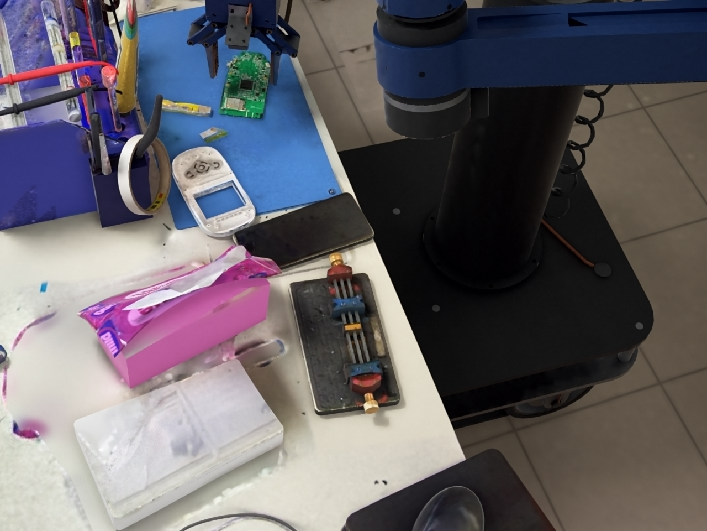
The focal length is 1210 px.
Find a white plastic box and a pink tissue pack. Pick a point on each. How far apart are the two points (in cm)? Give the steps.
White plastic box: pixel (161, 436), depth ~ 121.4 cm
Pink tissue pack: pixel (195, 322), depth ~ 125.0 cm
Gap in the image plane ~ 11.7 cm
Depth gap = 125.0 - 121.4 = 3.6 cm
Total distance = sqrt(gap in the image plane**2 + depth gap**2) = sqrt(11.7**2 + 3.6**2) = 12.2 cm
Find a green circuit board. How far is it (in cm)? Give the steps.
Position in the image: (243, 94)
Edge pixels: (224, 80), (267, 87)
Apparent span = sqrt((267 - 224)**2 + (87 - 80)**2) = 44 px
Real span ~ 5.5 cm
Depth = focal length * real span / apparent span = 1210 * 5.5 / 44 = 151.2 cm
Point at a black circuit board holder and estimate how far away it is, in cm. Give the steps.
Position in the image: (334, 348)
Edge pixels: (300, 347), (381, 325)
Apparent span = sqrt((381 - 300)**2 + (347 - 325)**2) = 84 px
Real span ~ 9.4 cm
Depth = focal length * real span / apparent span = 1210 * 9.4 / 84 = 135.4 cm
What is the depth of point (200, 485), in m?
1.215
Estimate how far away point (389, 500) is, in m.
1.224
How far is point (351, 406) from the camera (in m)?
1.273
